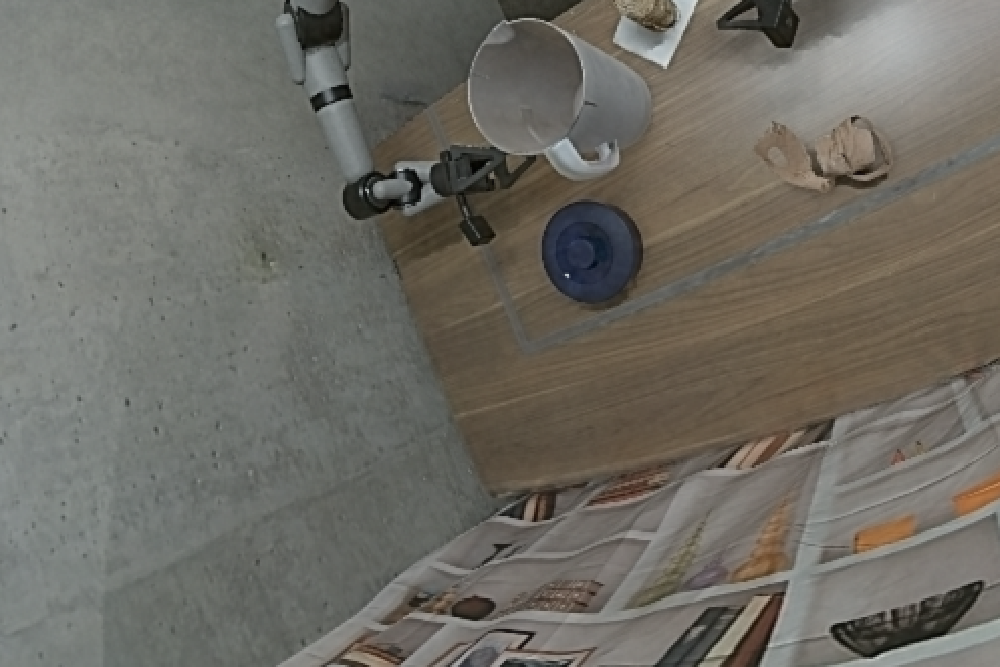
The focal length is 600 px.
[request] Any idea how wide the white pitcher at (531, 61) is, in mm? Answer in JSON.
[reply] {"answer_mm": 154}
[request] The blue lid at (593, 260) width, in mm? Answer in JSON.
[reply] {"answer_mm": 158}
